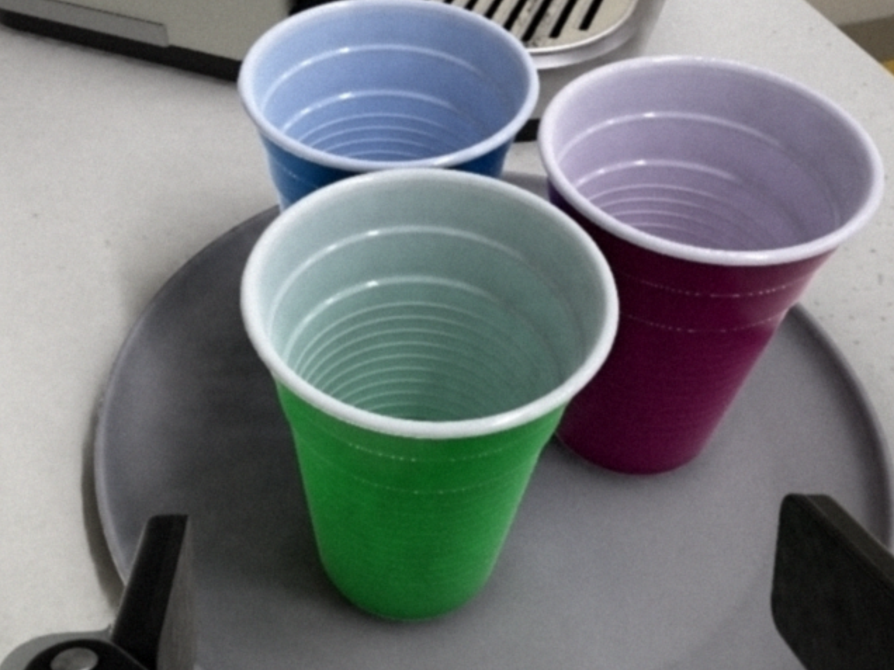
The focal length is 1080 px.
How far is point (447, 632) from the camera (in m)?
0.328
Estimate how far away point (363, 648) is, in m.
0.325
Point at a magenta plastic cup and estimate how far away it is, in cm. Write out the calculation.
Location: (726, 153)
Opposite edges: (539, 158), (775, 329)
Span in the image = sqrt((775 - 539)**2 + (329 - 158)**2) = 291 px
True span ~ 8.4 cm
Depth = focal length * true span / span in the image = 1080 * 8.4 / 291 = 31.2 cm
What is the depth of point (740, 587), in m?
0.335
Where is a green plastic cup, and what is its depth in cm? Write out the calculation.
Location: (503, 316)
Opposite edges: (312, 522), (495, 179)
Span in the image = sqrt((495 - 312)**2 + (522 - 179)**2) = 389 px
True span ~ 10.8 cm
Depth = focal length * true span / span in the image = 1080 * 10.8 / 389 = 30.0 cm
